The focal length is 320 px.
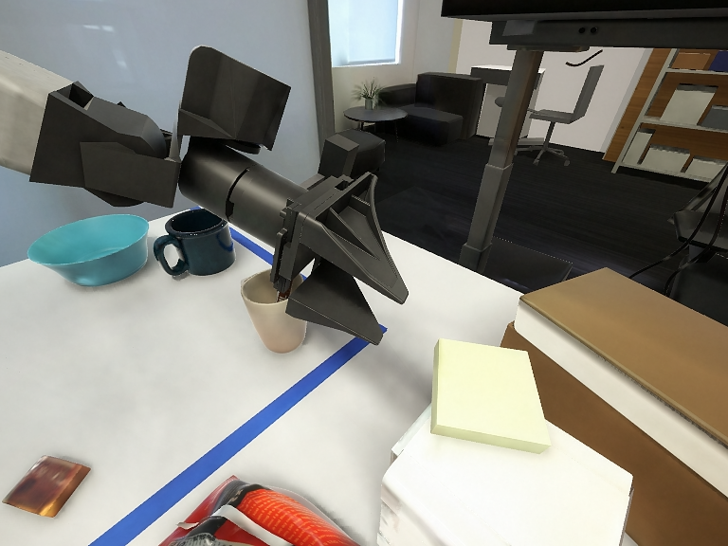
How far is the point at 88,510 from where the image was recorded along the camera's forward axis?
0.975 feet

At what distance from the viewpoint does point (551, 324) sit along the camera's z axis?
0.978ft

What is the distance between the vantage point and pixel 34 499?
291 millimetres

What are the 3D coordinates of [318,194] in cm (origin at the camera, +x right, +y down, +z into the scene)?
(-3.5, -5.9, 24.0)

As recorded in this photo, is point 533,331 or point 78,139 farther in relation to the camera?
point 533,331

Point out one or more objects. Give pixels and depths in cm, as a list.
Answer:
- blue bowl [83, 243]: 61.2 cm
- dark cup [201, 248]: 55.0 cm

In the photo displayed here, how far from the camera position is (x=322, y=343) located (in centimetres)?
46.5

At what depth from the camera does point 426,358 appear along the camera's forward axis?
0.447m

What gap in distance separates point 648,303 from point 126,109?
1.731 ft

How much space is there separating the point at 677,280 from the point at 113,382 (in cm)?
140.5

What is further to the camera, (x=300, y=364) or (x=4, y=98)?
(x=300, y=364)

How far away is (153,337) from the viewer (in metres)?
0.466

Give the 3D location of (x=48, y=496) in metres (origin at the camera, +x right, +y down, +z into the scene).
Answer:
(-0.292, 0.207, 0.293)

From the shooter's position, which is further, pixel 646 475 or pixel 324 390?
pixel 324 390

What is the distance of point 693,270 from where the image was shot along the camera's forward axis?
3.258 feet

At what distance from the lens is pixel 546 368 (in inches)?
12.21

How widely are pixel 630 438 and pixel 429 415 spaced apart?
0.174 meters

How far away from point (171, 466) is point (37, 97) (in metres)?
0.336
